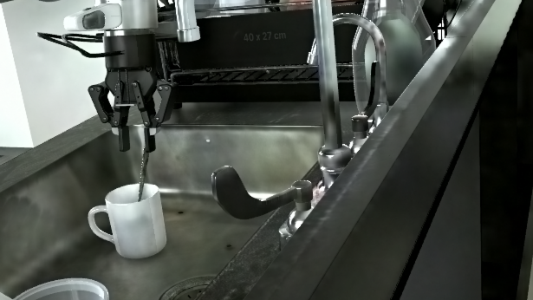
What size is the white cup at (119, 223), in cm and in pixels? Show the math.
Actual size ~ 10.9 cm
Edges: (91, 228), (163, 217)
Apparent size = sqrt((163 - 91)**2 + (228 - 217)**2) = 73 px
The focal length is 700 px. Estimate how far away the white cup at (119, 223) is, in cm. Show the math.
Depth = focal length * actual size / apparent size = 700 * 10.9 / 73 = 104.5 cm
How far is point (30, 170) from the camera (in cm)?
101.0
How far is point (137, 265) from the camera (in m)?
0.990
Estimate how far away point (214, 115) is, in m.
1.148
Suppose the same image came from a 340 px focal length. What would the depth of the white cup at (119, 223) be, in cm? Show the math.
Depth = focal length * actual size / apparent size = 340 * 10.9 / 73 = 50.8 cm
